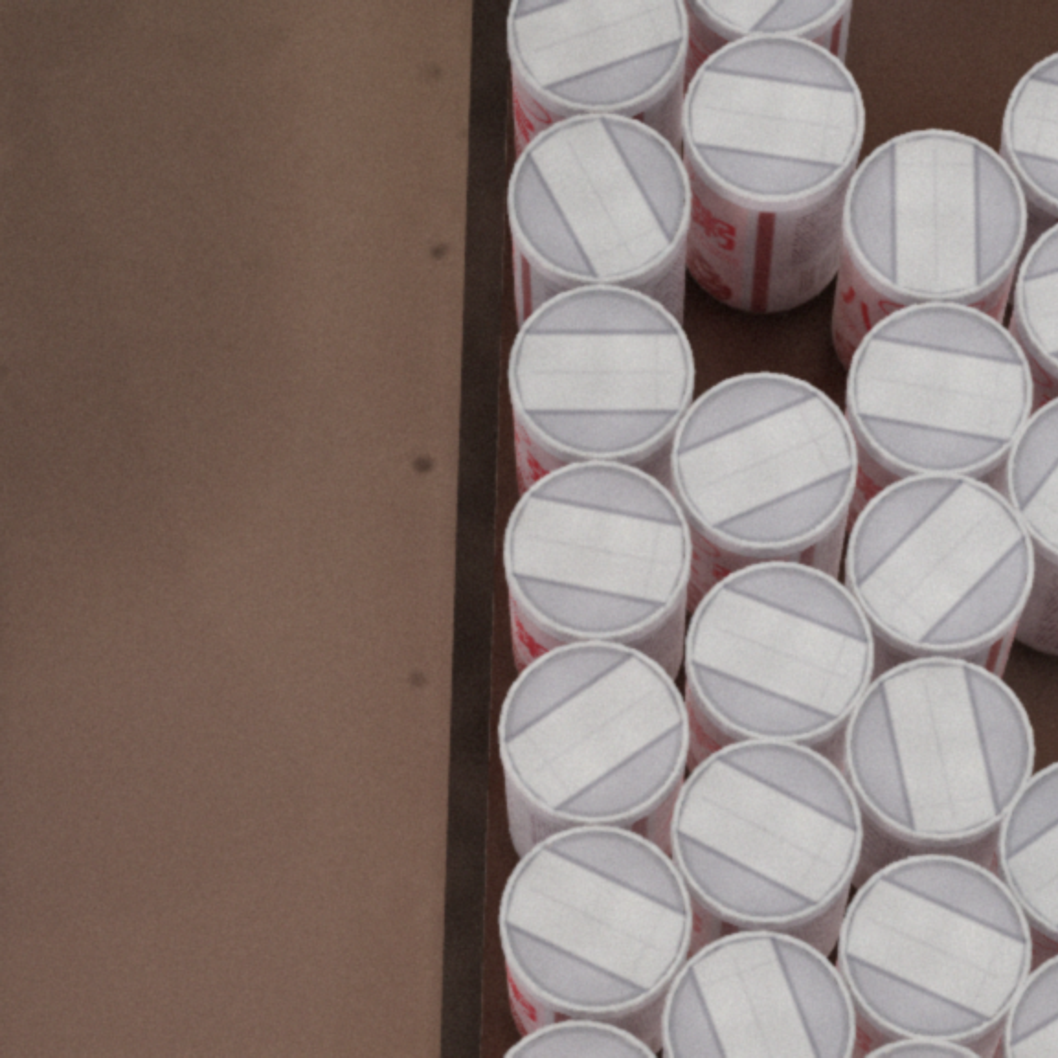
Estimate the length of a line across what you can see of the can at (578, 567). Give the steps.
True span ≈ 6.5 cm
Edges: (505, 564), (690, 573)
Span in pixels = sqrt((690 - 505)^2 + (573 - 564)^2) = 185 px
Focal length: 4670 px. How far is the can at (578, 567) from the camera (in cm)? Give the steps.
Depth = focal length * true span / span in pixels = 4670 * 6.5 / 185 = 164.1 cm
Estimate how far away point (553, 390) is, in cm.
165.2
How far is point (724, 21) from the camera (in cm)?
169.5
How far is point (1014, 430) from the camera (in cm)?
165.0
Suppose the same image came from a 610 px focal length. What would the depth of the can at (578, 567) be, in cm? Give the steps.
Depth = focal length * true span / span in pixels = 610 * 6.5 / 185 = 21.4 cm
